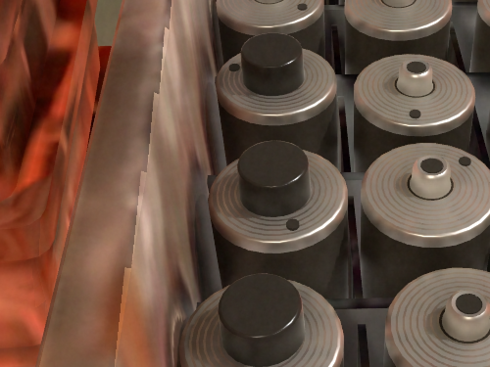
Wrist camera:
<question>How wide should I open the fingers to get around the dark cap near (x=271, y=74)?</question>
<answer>1.7 centimetres.</answer>
